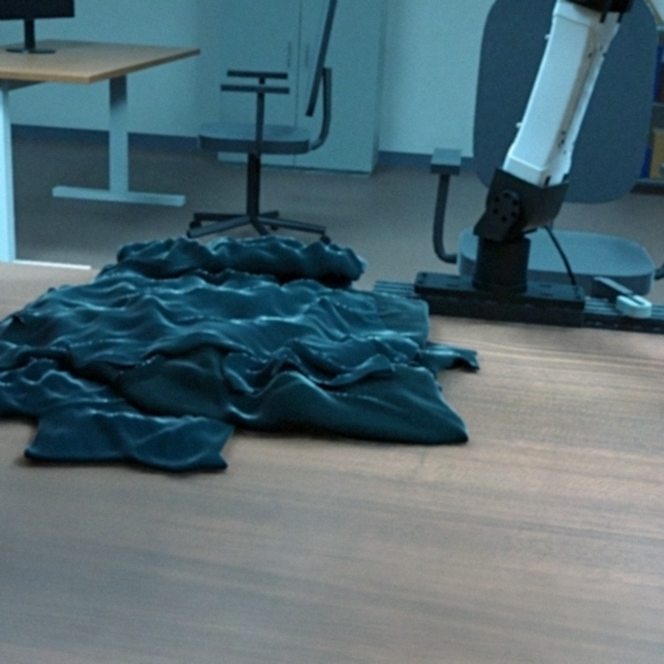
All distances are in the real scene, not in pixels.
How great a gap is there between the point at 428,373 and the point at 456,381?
7.3 cm

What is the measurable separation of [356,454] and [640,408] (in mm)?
304

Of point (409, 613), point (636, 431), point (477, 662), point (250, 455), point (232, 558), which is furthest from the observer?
point (636, 431)

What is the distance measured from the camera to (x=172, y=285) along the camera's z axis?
120.3cm

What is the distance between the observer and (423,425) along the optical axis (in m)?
0.936

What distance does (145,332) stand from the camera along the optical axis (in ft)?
3.500

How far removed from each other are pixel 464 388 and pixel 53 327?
1.347 feet

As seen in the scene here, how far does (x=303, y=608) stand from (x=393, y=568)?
0.080m

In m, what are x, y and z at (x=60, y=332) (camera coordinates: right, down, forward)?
(-0.265, 0.000, 1.072)

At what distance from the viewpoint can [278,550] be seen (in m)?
0.750

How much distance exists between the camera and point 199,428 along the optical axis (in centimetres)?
91.0

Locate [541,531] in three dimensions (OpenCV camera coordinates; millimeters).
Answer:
(152, 145, 796)

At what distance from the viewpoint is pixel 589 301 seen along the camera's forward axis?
51.88 inches

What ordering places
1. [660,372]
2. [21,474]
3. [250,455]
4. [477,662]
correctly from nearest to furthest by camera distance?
[477,662], [21,474], [250,455], [660,372]

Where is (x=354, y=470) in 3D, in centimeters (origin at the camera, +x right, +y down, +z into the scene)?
(1.8, 11.1, 87.6)

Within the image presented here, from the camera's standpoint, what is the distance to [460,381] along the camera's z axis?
1083 mm

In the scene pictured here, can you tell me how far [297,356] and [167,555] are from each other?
0.307 metres

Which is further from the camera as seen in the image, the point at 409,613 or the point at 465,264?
the point at 465,264

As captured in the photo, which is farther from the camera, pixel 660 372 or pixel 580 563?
pixel 660 372

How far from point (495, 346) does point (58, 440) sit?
1.688 ft

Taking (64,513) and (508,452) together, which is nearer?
(64,513)

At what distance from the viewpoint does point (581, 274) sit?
2564 millimetres

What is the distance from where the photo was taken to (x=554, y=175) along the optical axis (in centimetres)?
122.4
